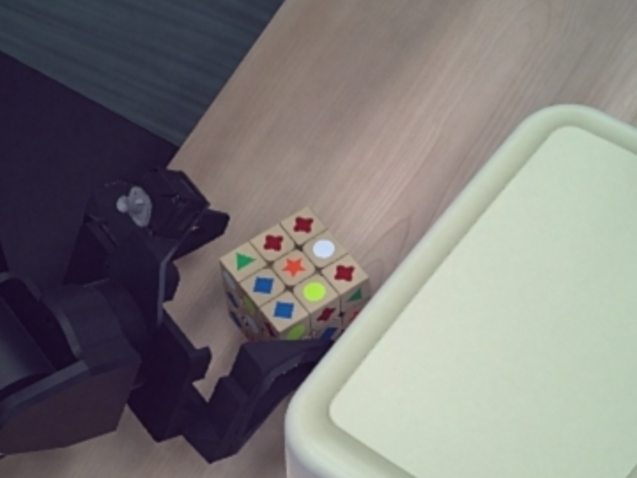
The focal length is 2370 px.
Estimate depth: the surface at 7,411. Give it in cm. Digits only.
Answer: 111.0
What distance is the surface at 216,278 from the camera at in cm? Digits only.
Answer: 129.4
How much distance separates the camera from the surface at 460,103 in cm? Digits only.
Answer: 135.1
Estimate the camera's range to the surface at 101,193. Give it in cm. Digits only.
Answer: 121.4
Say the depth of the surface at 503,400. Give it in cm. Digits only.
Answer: 106.6
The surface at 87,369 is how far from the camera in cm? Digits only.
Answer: 112.7
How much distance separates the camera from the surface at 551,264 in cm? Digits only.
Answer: 110.6
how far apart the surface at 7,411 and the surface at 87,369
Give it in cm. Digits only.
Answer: 4.4
